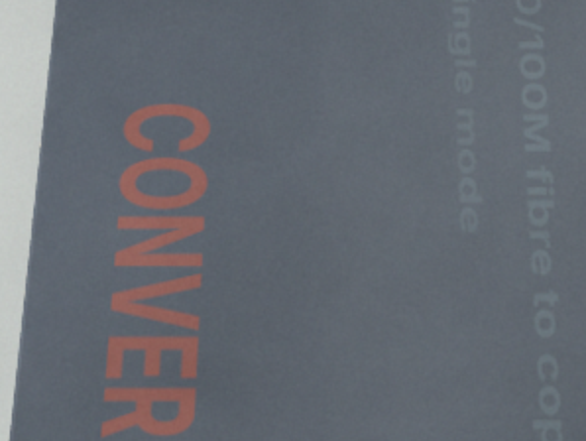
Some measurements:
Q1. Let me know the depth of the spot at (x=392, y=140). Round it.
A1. 11 cm

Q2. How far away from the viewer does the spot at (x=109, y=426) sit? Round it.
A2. 10 cm

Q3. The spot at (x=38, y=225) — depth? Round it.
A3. 11 cm

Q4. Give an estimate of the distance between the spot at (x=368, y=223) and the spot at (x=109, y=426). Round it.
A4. 3 cm

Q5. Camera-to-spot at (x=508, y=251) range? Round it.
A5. 10 cm

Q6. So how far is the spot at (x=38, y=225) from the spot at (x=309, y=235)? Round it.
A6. 3 cm

